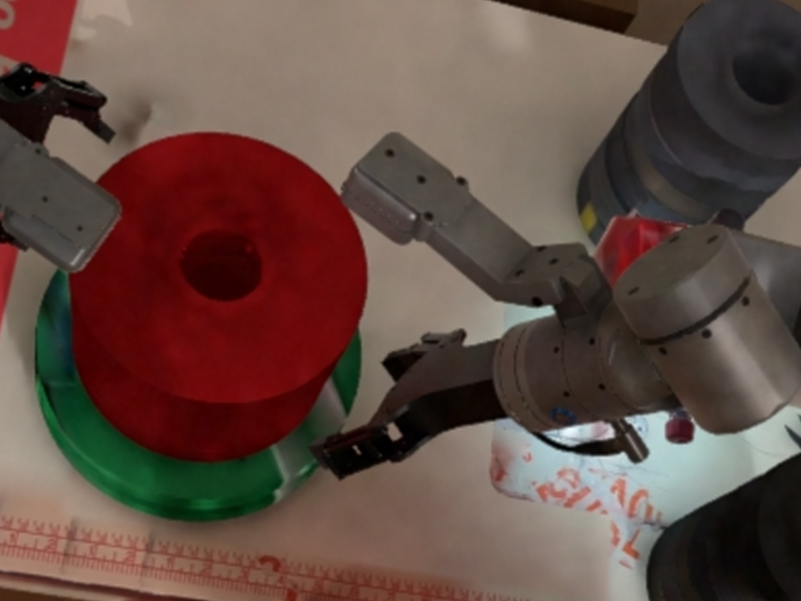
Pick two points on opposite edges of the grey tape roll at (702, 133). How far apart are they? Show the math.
Real span ≈ 12.0 cm
Edge pixels: (646, 77), (767, 199)
Span in pixels = √((767 - 646)² + (199 - 77)²) = 172 px
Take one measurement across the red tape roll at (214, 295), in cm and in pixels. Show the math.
Real span ≈ 20.3 cm
Edge pixels: (167, 456), (261, 140)
Span in pixels = √((261 - 167)² + (456 - 140)²) = 330 px
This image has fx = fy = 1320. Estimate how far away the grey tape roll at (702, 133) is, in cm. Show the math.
Depth = focal length × real span / span in pixels = 1320 × 12.0 / 172 = 92.1 cm
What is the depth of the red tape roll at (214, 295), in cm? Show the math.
Depth = focal length × real span / span in pixels = 1320 × 20.3 / 330 = 81.2 cm
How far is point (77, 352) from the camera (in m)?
0.816
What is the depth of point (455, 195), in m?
0.631
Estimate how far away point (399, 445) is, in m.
0.718
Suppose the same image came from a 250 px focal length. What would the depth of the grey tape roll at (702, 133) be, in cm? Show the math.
Depth = focal length × real span / span in pixels = 250 × 12.0 / 172 = 17.4 cm
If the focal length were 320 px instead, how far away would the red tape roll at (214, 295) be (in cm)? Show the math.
Depth = focal length × real span / span in pixels = 320 × 20.3 / 330 = 19.7 cm
